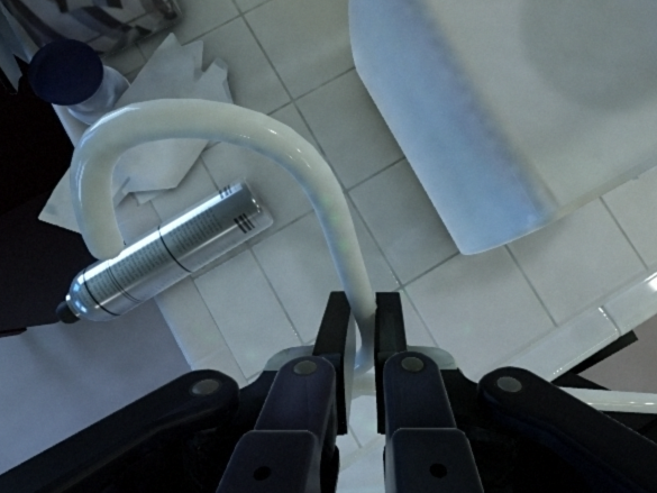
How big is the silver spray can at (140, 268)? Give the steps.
Real size ~ 20.8 cm
Edges: (58, 318), (260, 197)
Size in pixels = sqrt((260 - 58)**2 + (318 - 197)**2) = 235 px
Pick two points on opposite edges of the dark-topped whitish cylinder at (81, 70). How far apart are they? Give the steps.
Real size ~ 5.7 cm
Edges: (56, 104), (96, 51)
Size in pixels = sqrt((96 - 56)**2 + (104 - 51)**2) = 66 px
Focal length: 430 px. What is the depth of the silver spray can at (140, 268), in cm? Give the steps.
Distance = focal length * real size / size in pixels = 430 * 20.8 / 235 = 38.1 cm
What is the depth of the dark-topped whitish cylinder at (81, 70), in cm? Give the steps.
Distance = focal length * real size / size in pixels = 430 * 5.7 / 66 = 37.1 cm
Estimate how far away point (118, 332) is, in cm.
129.8
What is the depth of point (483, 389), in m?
0.083
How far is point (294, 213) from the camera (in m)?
0.437
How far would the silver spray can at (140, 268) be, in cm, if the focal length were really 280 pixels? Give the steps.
Distance = focal length * real size / size in pixels = 280 * 20.8 / 235 = 24.8 cm
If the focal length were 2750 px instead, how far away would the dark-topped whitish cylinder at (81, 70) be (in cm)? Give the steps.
Distance = focal length * real size / size in pixels = 2750 * 5.7 / 66 = 237.5 cm
